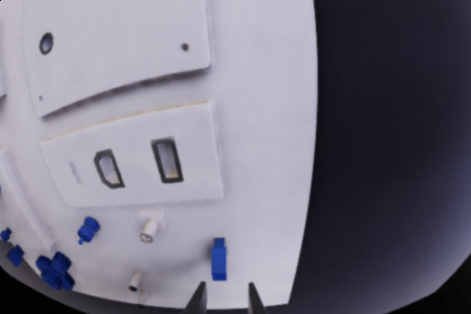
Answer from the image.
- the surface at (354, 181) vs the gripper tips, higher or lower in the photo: higher
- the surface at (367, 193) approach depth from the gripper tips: 1 inch
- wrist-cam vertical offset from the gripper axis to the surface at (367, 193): 2 inches up
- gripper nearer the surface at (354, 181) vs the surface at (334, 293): the surface at (354, 181)
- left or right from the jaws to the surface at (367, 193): right
